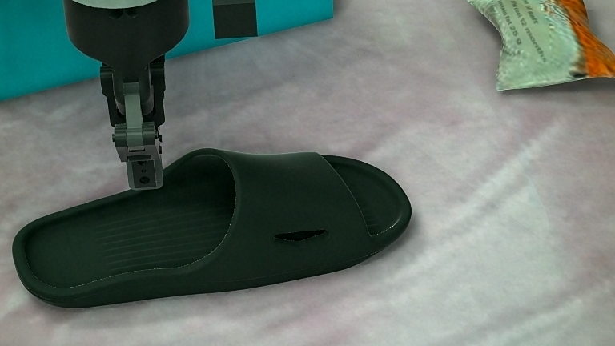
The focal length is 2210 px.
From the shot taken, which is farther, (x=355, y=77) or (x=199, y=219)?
(x=355, y=77)

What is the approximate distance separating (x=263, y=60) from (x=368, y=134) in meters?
0.114

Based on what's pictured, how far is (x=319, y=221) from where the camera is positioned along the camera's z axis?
149.8cm

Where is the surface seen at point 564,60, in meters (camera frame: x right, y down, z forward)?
(0.194, -0.085, 1.668)

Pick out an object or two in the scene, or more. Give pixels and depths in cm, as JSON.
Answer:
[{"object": "dark slipper", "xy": [268, 231], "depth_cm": 147.8}]

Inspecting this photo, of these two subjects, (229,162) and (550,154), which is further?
(550,154)

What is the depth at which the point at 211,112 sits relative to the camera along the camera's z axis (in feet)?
5.389

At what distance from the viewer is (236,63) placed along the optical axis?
1.687 metres

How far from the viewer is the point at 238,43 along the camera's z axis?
1705 millimetres

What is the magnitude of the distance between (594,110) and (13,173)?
0.437 meters

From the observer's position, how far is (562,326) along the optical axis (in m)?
1.494

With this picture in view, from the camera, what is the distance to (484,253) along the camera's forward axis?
1543 millimetres

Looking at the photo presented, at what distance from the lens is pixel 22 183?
5.164ft

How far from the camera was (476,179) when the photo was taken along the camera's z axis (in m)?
1.601

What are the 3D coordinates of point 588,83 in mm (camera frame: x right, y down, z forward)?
(215, -68, 1690)

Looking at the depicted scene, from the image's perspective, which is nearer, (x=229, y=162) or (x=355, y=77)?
(x=229, y=162)

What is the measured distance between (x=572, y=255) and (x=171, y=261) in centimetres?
28.1

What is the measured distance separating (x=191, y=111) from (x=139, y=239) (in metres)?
0.157
